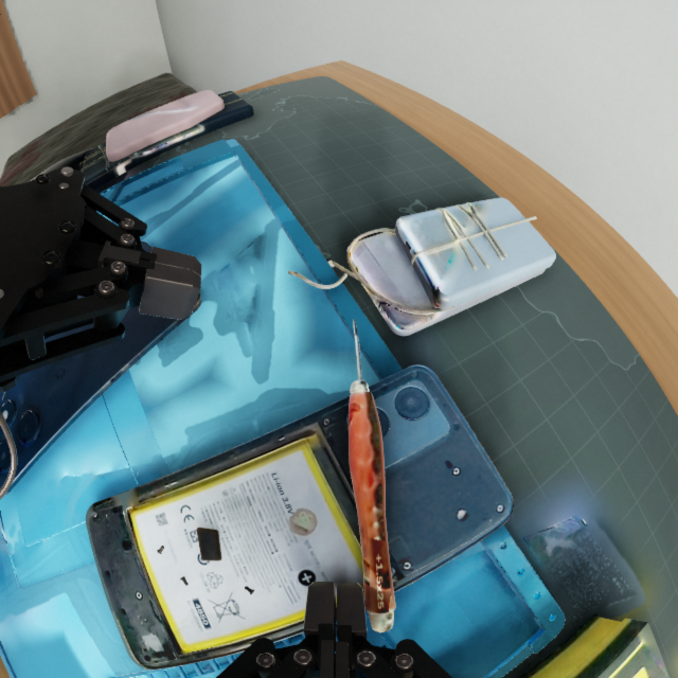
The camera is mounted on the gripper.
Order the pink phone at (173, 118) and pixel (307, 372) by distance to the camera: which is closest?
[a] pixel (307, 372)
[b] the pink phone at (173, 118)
a
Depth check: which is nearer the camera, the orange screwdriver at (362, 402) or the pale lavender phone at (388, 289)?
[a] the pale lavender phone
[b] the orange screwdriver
b
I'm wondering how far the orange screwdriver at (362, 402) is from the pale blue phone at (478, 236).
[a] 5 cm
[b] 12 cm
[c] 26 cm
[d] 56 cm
b
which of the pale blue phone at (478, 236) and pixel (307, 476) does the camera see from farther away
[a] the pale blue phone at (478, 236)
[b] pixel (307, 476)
a
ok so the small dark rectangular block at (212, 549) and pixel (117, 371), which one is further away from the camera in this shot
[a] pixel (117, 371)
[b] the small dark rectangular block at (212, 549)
a
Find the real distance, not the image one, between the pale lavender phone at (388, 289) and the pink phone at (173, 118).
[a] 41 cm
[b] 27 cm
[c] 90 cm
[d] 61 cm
b
